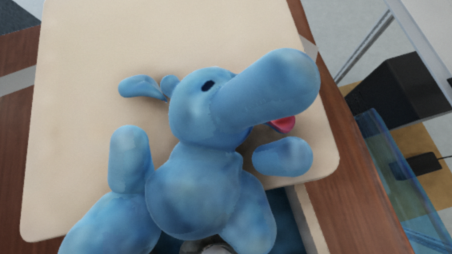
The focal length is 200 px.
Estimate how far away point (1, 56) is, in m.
0.25
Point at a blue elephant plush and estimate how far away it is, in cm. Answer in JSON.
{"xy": [226, 194], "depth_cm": 6.3}
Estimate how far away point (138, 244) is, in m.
0.06
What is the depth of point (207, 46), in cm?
11.1
